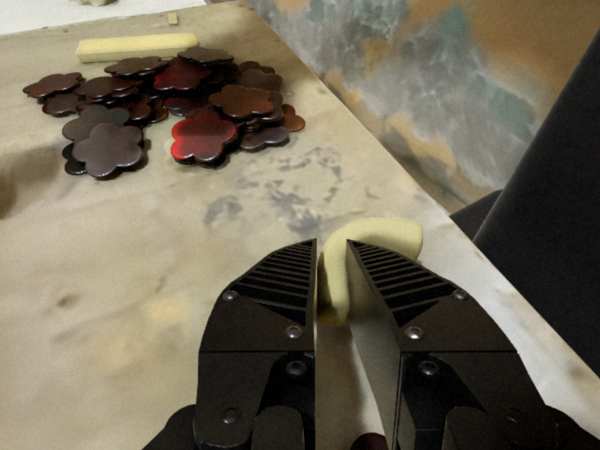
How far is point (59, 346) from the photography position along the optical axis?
0.147 meters

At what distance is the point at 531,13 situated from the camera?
0.634 metres

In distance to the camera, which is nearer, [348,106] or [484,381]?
[484,381]

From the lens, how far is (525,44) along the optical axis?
0.661 metres

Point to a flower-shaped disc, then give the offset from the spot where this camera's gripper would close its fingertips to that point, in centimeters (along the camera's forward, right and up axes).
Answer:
(269,131), offset (10.2, -3.0, 7.7)

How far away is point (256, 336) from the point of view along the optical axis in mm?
73

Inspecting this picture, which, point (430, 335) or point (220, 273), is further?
point (220, 273)

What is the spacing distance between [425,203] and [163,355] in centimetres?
14.7

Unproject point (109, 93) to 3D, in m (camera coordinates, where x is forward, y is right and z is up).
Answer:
(0.237, -0.124, 0.086)

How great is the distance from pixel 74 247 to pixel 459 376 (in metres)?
0.181

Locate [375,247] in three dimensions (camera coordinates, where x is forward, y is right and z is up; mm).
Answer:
(119, 25, -7)

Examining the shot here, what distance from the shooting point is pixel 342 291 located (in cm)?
12.0

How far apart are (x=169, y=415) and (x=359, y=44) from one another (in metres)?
1.113

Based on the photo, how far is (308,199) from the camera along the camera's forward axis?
0.200 m

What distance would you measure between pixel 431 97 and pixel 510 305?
2.769ft

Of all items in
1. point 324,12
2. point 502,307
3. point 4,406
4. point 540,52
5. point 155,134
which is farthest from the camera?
point 324,12

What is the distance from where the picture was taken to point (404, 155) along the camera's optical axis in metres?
1.056

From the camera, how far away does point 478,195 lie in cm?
87.8
